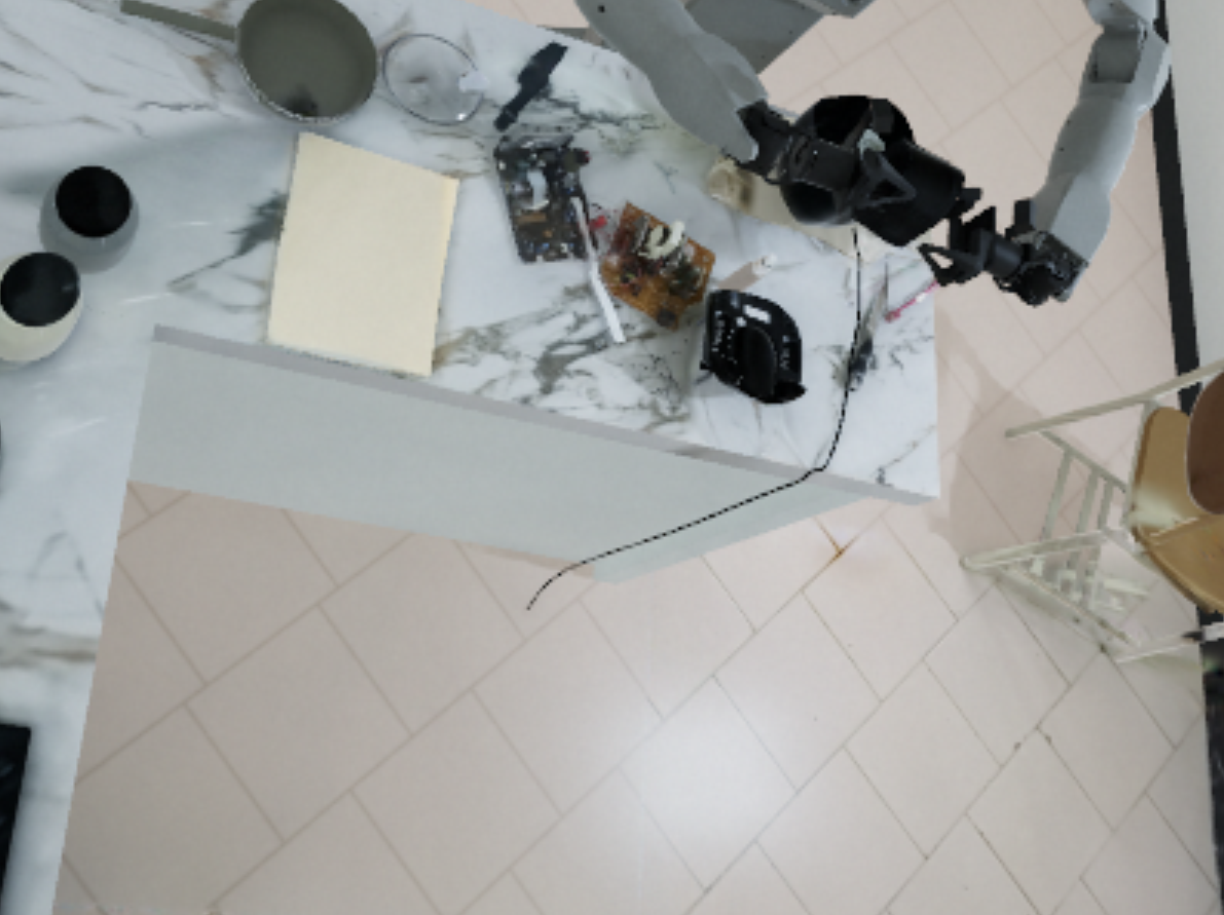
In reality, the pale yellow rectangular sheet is 23 cm wide.
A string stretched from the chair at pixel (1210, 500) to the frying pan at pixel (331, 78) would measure 204 cm.
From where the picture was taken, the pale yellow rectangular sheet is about 179 cm away.
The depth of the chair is 273 cm.
